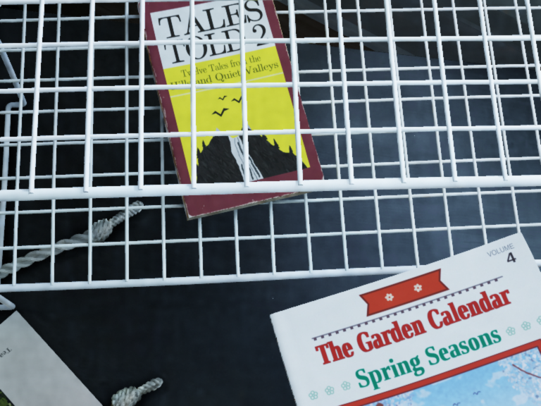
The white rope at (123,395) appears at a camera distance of 0.729 m.
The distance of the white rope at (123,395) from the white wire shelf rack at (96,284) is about 0.179 m.
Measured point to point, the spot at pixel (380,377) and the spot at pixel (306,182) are 0.103 m apart.
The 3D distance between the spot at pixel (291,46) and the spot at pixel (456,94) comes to 0.464 m.
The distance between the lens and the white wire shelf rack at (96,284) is 0.590 m.
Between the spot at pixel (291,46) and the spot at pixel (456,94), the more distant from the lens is the spot at pixel (456,94).
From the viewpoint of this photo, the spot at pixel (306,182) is 0.416 m away.
